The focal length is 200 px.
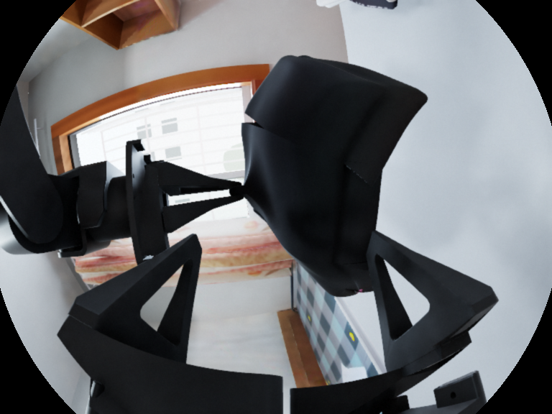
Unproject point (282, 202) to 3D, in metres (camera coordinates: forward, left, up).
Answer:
(0.121, -0.004, 0.003)

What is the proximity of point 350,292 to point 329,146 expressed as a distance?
0.455 ft

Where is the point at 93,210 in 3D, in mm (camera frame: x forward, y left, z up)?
(105, 138, -2)

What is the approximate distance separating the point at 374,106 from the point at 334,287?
151mm

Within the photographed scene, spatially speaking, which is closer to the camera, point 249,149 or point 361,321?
point 249,149

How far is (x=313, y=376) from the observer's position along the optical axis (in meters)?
1.001

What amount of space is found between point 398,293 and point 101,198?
0.390 metres

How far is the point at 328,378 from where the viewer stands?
83.6 centimetres

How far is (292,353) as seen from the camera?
3.983 feet

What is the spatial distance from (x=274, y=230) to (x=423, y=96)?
5.41 inches

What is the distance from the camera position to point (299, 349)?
122.7cm

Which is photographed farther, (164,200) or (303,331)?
(303,331)

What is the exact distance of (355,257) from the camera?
0.113 metres

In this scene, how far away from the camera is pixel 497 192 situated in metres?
0.099

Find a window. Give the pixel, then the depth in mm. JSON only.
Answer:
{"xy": [208, 82], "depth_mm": 901}

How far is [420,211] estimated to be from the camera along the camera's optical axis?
0.691ft

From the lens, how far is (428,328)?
0.048 meters

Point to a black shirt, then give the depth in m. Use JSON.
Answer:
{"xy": [307, 203], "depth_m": 0.100}

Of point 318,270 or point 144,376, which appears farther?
point 318,270
